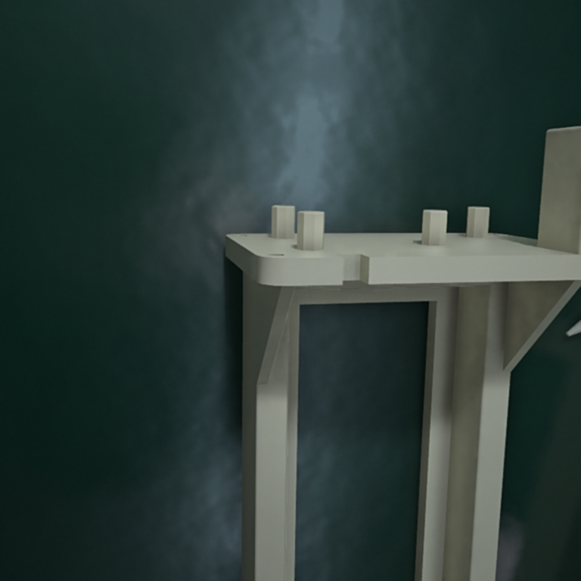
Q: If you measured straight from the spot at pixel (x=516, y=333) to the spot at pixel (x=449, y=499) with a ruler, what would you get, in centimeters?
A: Approximately 4.4 cm.
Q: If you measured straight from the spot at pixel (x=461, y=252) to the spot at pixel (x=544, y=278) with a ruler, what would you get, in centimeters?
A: Approximately 1.3 cm.
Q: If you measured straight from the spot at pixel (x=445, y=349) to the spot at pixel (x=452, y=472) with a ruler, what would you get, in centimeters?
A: Approximately 2.8 cm.
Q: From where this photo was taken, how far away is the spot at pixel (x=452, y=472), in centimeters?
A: It's about 14.8 cm away.
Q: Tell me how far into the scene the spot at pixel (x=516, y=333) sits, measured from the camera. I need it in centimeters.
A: Close to 12.9 cm.
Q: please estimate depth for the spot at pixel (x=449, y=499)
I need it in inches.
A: 5.9 in, roughly.
